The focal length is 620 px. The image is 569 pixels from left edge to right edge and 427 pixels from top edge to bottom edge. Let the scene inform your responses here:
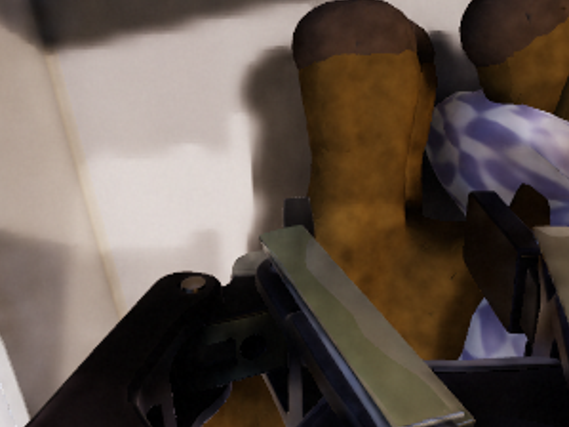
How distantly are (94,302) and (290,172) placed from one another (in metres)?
0.085

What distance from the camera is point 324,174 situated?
18.4cm

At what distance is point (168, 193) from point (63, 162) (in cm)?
3.9

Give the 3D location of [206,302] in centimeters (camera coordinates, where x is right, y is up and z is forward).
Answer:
(-1.5, -1.7, 11.5)

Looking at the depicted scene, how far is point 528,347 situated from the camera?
13.5 centimetres

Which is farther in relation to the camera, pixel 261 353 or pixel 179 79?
pixel 179 79

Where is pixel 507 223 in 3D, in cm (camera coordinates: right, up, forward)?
(5.2, -0.2, 14.6)

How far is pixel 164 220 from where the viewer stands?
0.753 feet

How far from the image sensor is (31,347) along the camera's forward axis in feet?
0.489

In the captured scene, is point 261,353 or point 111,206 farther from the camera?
point 111,206

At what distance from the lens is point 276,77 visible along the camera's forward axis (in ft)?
0.733

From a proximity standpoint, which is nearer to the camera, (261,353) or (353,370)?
(353,370)

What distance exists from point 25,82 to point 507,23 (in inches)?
5.56

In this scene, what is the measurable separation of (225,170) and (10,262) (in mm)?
97

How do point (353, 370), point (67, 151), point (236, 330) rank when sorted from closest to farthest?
point (353, 370), point (236, 330), point (67, 151)

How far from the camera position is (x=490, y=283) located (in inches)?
6.00

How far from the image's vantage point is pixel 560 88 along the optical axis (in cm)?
18.0

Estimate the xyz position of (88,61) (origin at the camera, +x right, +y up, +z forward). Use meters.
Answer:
(-0.068, 0.053, 0.212)

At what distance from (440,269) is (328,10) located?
0.085 meters

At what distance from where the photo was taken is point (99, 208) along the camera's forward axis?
0.225m

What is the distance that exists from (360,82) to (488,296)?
69 mm

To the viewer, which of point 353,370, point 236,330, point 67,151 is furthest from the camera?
point 67,151

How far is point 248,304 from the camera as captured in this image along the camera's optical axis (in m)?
0.123
